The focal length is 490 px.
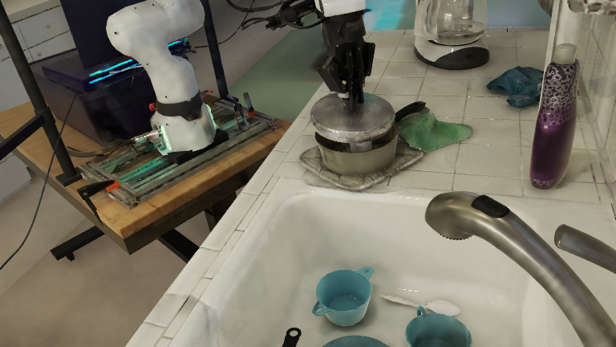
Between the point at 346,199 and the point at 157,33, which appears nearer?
the point at 346,199

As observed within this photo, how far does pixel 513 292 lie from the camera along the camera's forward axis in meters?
0.84

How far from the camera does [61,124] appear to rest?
5.697 ft

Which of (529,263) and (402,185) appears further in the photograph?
(402,185)

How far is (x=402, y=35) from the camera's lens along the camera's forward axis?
158.1 cm

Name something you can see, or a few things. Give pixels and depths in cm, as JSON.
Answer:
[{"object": "silver pot lid", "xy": [326, 118], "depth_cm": 88.0}, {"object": "grey pot holder", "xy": [412, 154], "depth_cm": 93.5}, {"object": "faucet", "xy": [508, 226], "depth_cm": 44.9}, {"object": "purple bottle", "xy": [545, 164], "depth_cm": 77.0}, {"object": "large teal container", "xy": [339, 295], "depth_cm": 92.5}, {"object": "coffee pot", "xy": [459, 14], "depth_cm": 123.2}]

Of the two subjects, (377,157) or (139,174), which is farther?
(139,174)

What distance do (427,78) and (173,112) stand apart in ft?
2.17

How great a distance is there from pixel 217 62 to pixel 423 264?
3.392 ft

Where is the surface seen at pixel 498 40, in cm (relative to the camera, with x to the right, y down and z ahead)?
(55.7, -38.8, 143.4)

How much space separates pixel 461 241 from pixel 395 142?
210 mm

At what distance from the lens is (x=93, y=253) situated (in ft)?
7.58

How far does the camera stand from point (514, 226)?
44.8cm

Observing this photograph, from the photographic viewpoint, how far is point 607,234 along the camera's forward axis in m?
0.71

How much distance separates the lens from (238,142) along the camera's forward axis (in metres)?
1.43

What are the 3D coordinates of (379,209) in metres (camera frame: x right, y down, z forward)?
(0.127, 0.063, 0.866)

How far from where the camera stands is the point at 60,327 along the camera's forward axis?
6.350 ft

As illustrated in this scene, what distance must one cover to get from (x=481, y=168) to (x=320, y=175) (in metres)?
0.29
